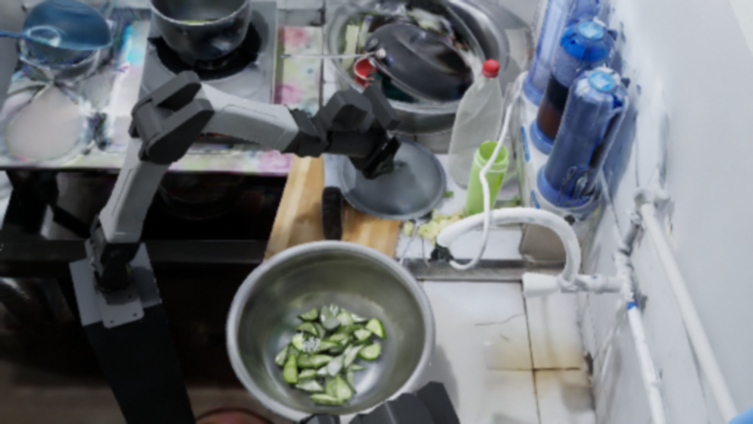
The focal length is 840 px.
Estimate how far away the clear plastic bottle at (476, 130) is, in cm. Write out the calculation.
Physical span ≈ 8.6 cm
Edge pixels: (454, 125), (498, 135)
Span in the image = √((498 - 454)² + (135 - 125)²) = 45 px
Distance from the camera = focal length · physical span / span in the image = 840 · 8.6 / 45 = 160.5 cm
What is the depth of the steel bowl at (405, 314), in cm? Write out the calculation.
Physical span ≈ 34.3 cm
Edge pixels: (236, 374), (420, 286)
Span in the image = √((420 - 236)² + (374 - 286)²) = 204 px
Distance from the camera = focal length · physical span / span in the image = 840 · 34.3 / 204 = 141.2 cm
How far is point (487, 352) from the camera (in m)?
1.57
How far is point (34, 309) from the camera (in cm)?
231.8
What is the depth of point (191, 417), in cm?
193.5
